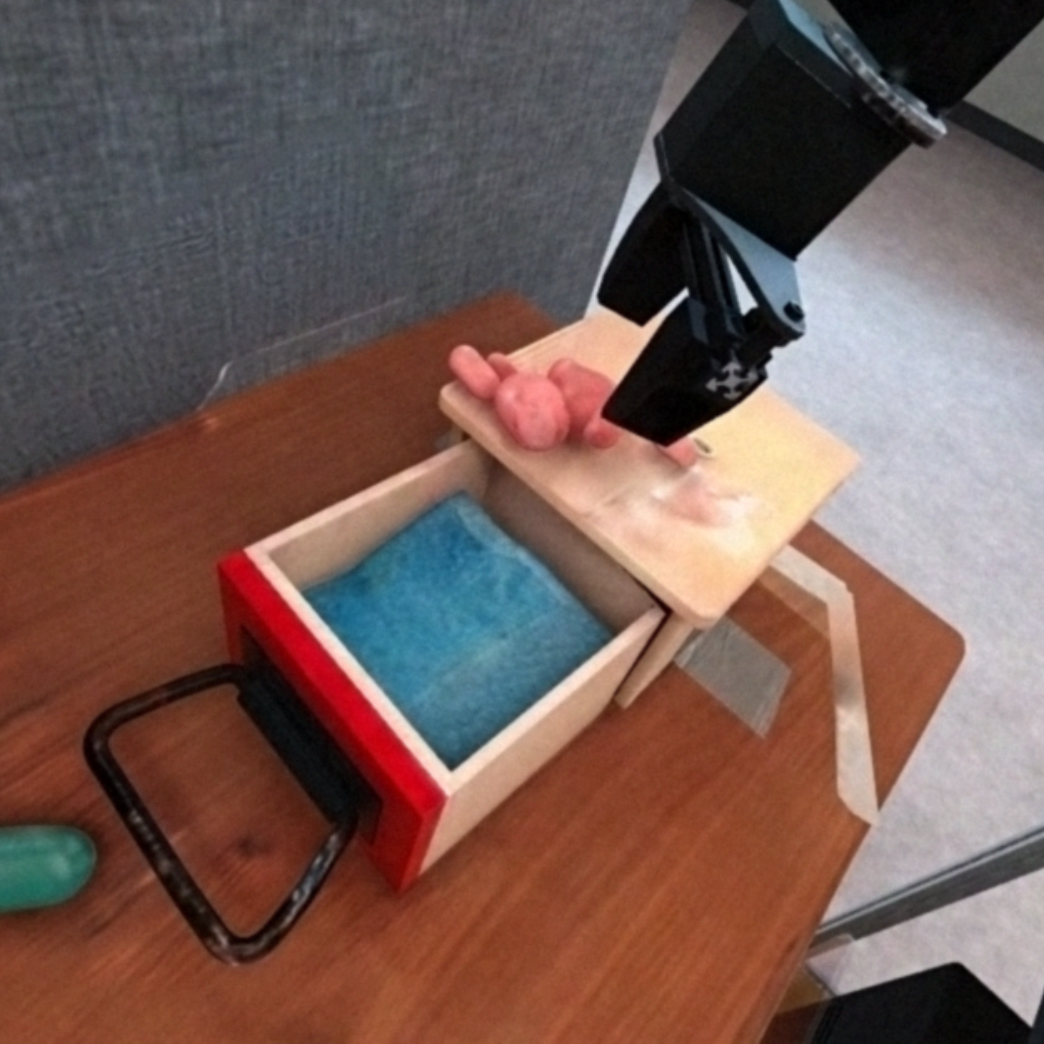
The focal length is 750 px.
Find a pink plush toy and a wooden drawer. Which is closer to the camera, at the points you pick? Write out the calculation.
Pink plush toy: pixel (571, 401), depth: about 31.5 cm
Wooden drawer: pixel (306, 662), depth: about 25.1 cm
Compare the depths: 25.1 < 31.5
Closer to the camera: wooden drawer
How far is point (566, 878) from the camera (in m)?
0.312
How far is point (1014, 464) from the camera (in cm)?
189.0
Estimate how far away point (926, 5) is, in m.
0.164
